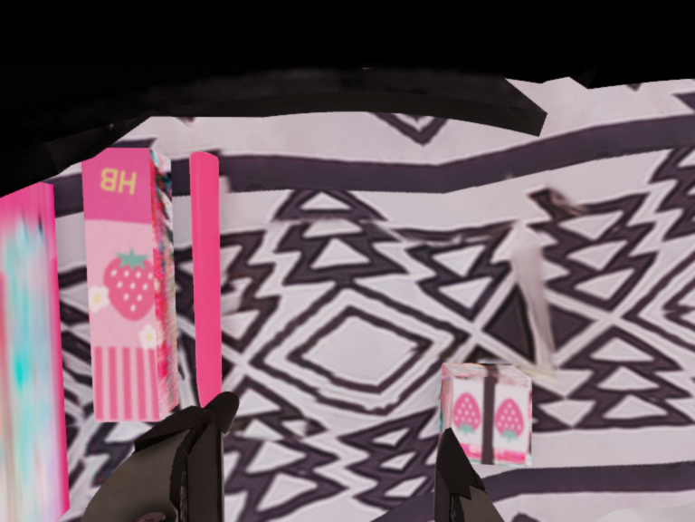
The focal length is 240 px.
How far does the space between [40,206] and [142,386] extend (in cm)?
13.3

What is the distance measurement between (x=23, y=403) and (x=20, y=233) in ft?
0.342

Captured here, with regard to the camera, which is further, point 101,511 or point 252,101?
point 101,511

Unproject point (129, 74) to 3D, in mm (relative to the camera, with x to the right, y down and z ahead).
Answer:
(-12, -11, 14)

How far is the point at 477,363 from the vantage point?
0.169 metres

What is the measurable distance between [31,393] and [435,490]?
9.40 inches

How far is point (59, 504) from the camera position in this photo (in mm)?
165

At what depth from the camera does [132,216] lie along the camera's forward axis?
146 millimetres

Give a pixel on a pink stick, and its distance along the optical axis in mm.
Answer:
[213,377], 156 mm

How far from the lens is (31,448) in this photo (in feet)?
0.494

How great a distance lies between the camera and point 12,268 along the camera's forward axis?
0.465 feet

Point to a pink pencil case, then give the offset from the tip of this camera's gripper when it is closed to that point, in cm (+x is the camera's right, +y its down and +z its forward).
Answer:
(135, 287), offset (-12.6, -6.4, 3.9)

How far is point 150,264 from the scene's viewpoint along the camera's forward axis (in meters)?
0.148

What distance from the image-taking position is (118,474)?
0.200 feet

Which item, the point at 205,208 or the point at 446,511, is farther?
the point at 205,208

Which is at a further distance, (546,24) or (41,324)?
(41,324)

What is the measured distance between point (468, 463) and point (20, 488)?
25.7 centimetres

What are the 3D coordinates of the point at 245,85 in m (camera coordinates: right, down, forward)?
(-0.007, -0.011, 0.015)

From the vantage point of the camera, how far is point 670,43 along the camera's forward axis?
11 millimetres
